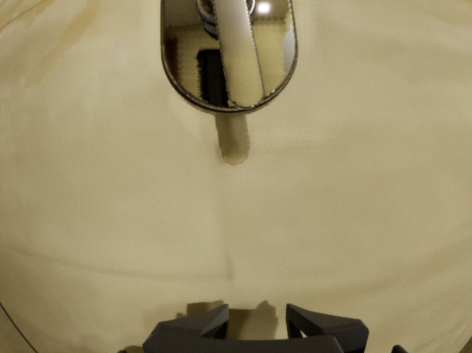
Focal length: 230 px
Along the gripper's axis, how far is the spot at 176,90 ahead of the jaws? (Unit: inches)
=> 0.3 inches.
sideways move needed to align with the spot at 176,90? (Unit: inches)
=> Left by 2.4 inches.
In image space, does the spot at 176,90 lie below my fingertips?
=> No.
